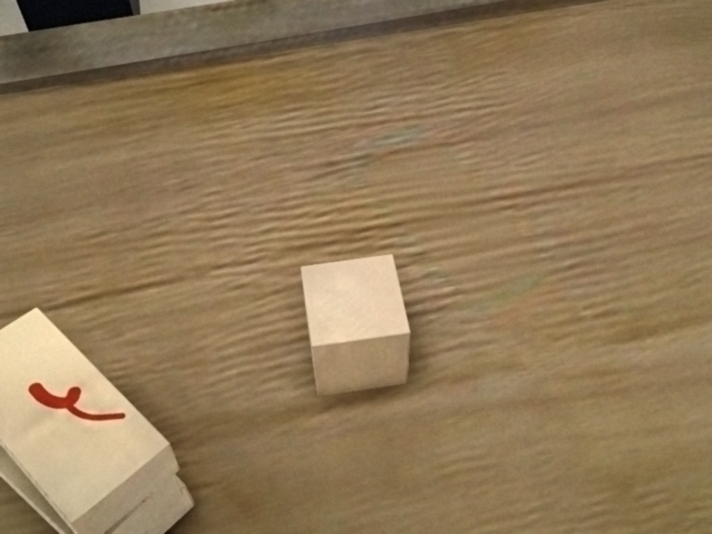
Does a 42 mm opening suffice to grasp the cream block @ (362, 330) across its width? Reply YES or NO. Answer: YES
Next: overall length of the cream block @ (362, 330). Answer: 41 mm
